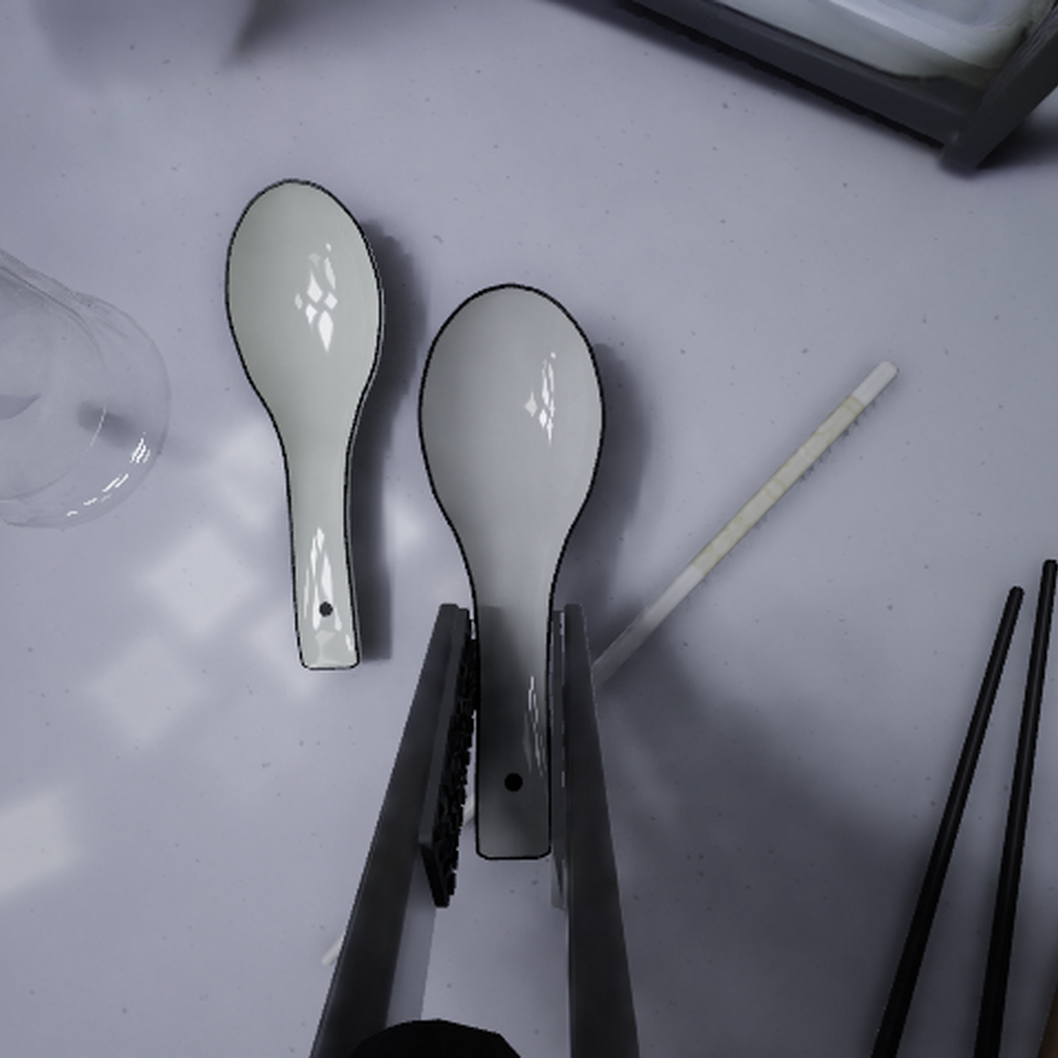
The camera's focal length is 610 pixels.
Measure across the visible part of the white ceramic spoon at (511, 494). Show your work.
True size ≈ 13.0 cm
Opposite edges: (511, 282), (511, 859)
Size in pixels = 859 − 282 = 577 px
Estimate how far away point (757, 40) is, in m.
0.165
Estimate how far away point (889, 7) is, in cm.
15.0
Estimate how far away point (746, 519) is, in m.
0.167
